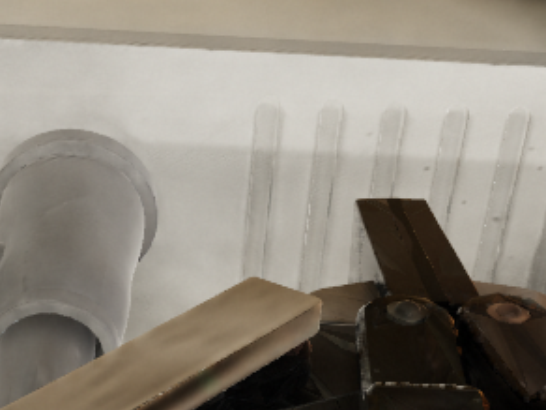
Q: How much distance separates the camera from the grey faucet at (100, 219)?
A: 27.6 centimetres
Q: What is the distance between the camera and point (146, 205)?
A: 30.6 centimetres
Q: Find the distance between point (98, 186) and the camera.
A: 28.6 centimetres
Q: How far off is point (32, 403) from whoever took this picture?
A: 9.9 centimetres
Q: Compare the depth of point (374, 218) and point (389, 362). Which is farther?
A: point (374, 218)
